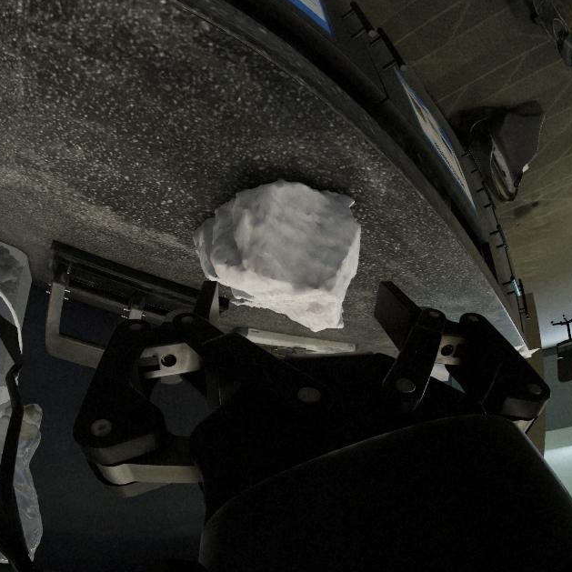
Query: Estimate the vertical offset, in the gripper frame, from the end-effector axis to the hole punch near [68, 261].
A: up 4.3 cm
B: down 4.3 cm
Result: B
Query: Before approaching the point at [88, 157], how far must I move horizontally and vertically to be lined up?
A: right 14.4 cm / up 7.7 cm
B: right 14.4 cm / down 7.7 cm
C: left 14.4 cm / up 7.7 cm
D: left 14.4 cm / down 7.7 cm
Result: C
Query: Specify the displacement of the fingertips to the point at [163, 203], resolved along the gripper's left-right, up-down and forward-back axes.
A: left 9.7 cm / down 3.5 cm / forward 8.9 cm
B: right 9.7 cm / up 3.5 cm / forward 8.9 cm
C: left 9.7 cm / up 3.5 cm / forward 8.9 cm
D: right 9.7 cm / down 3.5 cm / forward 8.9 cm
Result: C
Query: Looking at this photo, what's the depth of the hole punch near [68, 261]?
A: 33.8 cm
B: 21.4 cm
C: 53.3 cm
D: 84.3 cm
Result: A
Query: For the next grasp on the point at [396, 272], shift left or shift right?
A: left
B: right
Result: B
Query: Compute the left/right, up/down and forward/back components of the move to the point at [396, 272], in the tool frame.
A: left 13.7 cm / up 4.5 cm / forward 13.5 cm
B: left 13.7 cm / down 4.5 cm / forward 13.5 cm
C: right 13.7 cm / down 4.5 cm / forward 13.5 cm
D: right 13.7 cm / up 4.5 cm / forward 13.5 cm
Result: C
